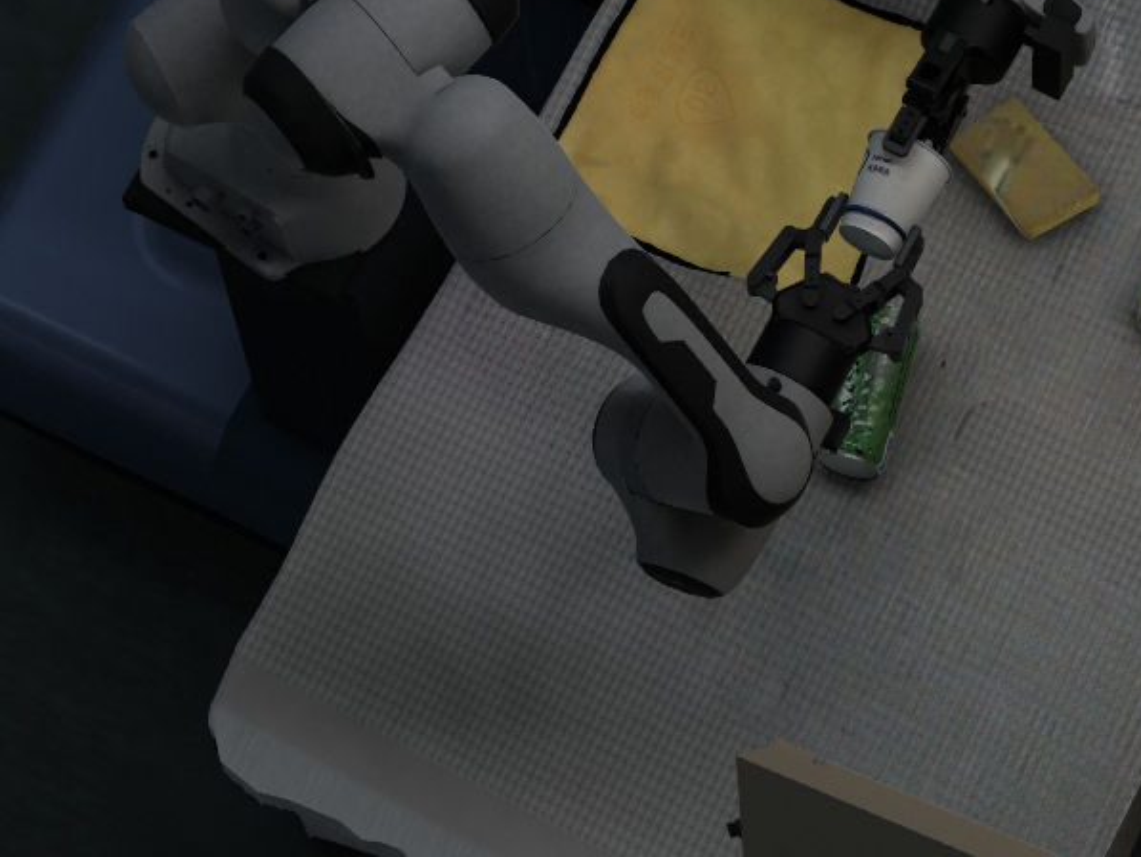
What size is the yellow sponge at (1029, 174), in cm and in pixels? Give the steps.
Physical size ≈ 11.3 cm
Edges: (980, 118), (1067, 219)
Apparent size = sqrt((1067 - 980)^2 + (219 - 118)^2) = 133 px
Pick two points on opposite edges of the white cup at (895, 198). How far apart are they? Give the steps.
Physical size ≈ 6.0 cm
Edges: (854, 183), (926, 210)
Apparent size = sqrt((926 - 854)^2 + (210 - 183)^2) = 77 px
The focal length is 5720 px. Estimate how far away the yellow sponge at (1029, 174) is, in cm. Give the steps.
Distance = focal length * physical size / apparent size = 5720 * 11.3 / 133 = 486.0 cm
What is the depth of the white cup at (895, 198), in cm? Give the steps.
Distance = focal length * physical size / apparent size = 5720 * 6.0 / 77 = 445.7 cm
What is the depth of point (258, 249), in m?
4.764
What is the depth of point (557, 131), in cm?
481.7
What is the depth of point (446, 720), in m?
4.628
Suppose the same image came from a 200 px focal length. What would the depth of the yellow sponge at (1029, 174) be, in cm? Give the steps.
Distance = focal length * physical size / apparent size = 200 * 11.3 / 133 = 17.0 cm
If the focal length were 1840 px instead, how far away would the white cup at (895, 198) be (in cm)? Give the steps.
Distance = focal length * physical size / apparent size = 1840 * 6.0 / 77 = 143.4 cm
